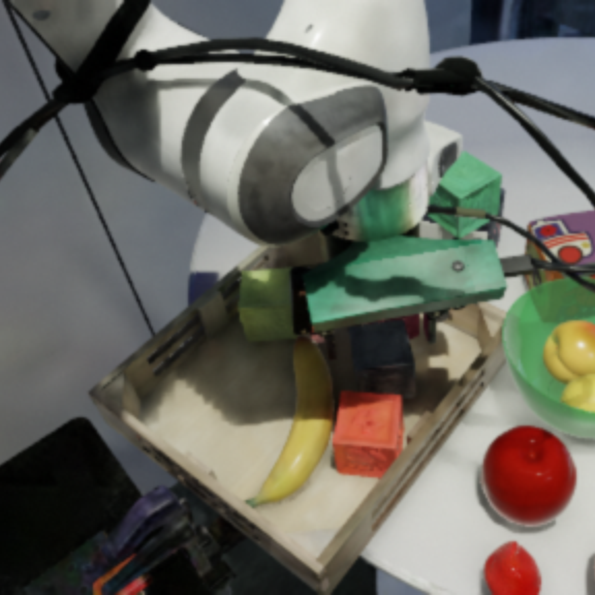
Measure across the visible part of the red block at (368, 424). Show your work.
Real span ≈ 7.4 cm
Opposite edges: (365, 477), (371, 392)
Span in the image = √((371 - 365)² + (477 - 392)²) = 85 px
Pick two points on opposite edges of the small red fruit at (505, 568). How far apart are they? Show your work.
Real span ≈ 3.9 cm
Opposite edges: (483, 568), (538, 568)
Span in the image = 538 - 483 = 55 px
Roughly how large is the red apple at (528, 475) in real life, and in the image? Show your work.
Real span ≈ 7.8 cm
Opposite edges: (528, 425), (528, 526)
Span in the image = 526 - 425 = 101 px
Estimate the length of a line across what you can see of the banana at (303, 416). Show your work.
Real span ≈ 14.6 cm
Opposite edges: (277, 501), (323, 355)
Span in the image = √((323 - 277)² + (501 - 355)²) = 153 px
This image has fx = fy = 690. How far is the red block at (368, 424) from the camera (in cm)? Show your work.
Distance from the camera = focal length × real span / span in the image = 690 × 7.4 / 85 = 60.1 cm
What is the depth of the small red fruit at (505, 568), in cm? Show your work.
Distance from the camera = focal length × real span / span in the image = 690 × 3.9 / 55 = 48.9 cm
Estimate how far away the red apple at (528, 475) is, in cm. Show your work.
Distance from the camera = focal length × real span / span in the image = 690 × 7.8 / 101 = 53.3 cm
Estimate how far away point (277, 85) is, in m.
0.364
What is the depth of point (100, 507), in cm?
66.5
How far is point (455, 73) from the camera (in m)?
0.297
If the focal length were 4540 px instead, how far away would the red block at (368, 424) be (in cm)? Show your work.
Distance from the camera = focal length × real span / span in the image = 4540 × 7.4 / 85 = 395.2 cm
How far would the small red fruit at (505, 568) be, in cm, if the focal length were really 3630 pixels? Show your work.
Distance from the camera = focal length × real span / span in the image = 3630 × 3.9 / 55 = 257.4 cm
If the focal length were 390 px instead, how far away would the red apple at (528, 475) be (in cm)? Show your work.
Distance from the camera = focal length × real span / span in the image = 390 × 7.8 / 101 = 30.1 cm
